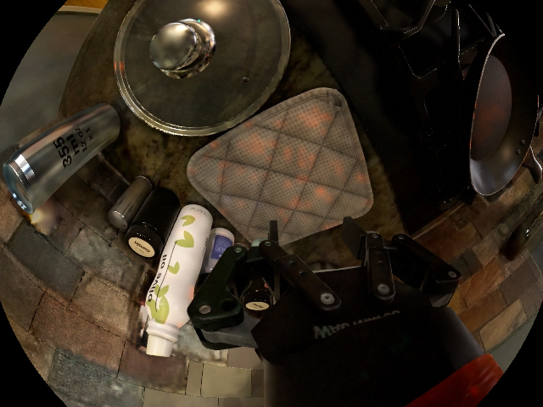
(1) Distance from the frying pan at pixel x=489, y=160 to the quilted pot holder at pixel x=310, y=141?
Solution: 0.268 m
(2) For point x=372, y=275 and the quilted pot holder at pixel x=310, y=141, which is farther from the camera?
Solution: The quilted pot holder at pixel x=310, y=141
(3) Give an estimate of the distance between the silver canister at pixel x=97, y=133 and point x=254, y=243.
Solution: 0.202 m
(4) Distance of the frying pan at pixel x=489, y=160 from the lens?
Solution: 0.151 m
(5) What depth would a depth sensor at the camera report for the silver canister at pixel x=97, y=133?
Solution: 0.145 m
